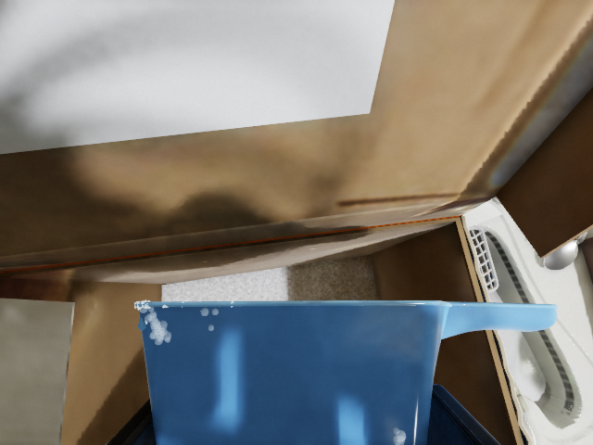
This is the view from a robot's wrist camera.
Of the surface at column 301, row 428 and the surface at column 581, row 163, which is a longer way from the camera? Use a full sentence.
Between the surface at column 301, row 428 and the surface at column 581, row 163, the greater distance from the camera belongs to the surface at column 581, row 163.
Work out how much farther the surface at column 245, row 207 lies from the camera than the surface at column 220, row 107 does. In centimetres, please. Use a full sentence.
Compared with the surface at column 220, row 107, the surface at column 245, row 207 is farther from the lens by 3.6 cm.
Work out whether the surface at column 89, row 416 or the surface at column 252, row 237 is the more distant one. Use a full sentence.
Of the surface at column 89, row 416 and the surface at column 252, row 237, the more remote from the camera is the surface at column 89, row 416.
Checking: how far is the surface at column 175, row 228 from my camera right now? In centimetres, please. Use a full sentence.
The surface at column 175, row 228 has a depth from the camera of 11.4 cm.
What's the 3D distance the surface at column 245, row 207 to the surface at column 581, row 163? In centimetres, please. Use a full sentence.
The real-world distance between the surface at column 245, row 207 and the surface at column 581, row 163 is approximately 11.5 cm.
